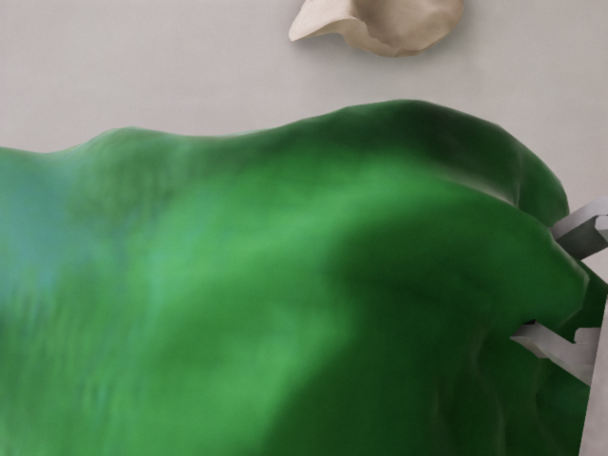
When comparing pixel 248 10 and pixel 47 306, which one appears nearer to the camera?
pixel 47 306

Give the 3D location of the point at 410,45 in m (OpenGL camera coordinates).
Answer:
(0.057, 0.098, -0.878)

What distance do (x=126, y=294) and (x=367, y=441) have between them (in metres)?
0.112

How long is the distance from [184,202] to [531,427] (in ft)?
0.495

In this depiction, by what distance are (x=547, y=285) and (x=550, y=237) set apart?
0.017m

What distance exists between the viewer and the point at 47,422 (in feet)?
1.909

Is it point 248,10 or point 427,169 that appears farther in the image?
point 248,10

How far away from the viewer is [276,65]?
88.5cm

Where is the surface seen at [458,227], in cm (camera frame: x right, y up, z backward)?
(5.1, 0.0, -54.2)

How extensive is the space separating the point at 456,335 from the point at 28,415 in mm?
159

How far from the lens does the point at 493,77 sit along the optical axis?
34.38 inches

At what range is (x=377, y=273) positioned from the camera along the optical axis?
54.7 centimetres

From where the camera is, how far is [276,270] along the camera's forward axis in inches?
21.91

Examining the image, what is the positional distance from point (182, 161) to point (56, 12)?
0.324 metres

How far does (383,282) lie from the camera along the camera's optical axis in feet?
1.793

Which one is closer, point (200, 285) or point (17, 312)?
point (200, 285)

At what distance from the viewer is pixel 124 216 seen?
2.031 feet

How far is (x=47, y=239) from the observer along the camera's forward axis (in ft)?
2.049

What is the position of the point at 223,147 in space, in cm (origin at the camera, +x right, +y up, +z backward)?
(-3.0, 3.0, -60.9)

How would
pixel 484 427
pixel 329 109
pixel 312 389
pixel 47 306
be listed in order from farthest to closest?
pixel 329 109 > pixel 47 306 > pixel 484 427 > pixel 312 389

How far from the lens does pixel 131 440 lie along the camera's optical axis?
0.553 m

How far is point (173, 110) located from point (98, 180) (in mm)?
240

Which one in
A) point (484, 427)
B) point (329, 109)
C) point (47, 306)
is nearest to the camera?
point (484, 427)
